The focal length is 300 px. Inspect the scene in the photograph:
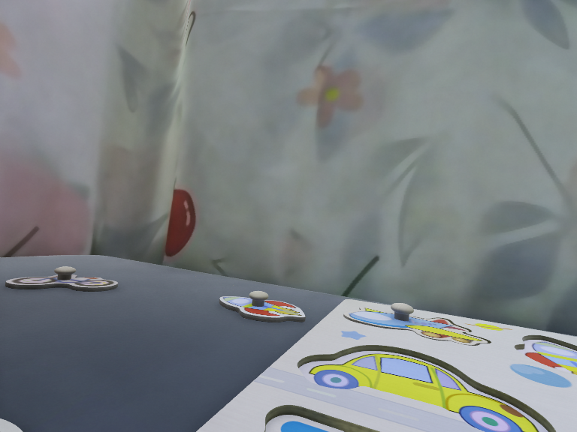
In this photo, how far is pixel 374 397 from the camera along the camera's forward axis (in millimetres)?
94

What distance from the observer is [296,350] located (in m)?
0.13

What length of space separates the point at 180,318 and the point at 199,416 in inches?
3.73

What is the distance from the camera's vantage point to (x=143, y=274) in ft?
0.98

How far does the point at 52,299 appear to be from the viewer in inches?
7.40

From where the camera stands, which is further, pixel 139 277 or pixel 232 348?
pixel 139 277

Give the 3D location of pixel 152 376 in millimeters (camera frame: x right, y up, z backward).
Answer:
(-50, -59, -108)

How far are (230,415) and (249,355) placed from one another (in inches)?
2.12

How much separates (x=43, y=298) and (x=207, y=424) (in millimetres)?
175

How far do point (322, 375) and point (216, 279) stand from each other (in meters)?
0.22

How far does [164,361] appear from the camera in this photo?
0.394 ft

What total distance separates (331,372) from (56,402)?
9.0 centimetres

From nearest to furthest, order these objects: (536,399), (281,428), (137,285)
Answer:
(281,428) → (536,399) → (137,285)

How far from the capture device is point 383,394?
0.10 metres

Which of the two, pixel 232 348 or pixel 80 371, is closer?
pixel 80 371

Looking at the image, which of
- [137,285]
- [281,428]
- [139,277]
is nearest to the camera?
[281,428]

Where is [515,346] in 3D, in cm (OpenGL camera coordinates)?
(11.8, -6.8, -15.4)

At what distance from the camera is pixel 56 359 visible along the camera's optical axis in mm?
114

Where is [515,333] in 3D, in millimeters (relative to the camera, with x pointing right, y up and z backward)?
(136, -70, -177)

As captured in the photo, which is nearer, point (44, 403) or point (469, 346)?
point (44, 403)

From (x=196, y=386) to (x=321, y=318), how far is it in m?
0.11

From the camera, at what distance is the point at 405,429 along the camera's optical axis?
7.9cm

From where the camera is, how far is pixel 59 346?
0.408 feet
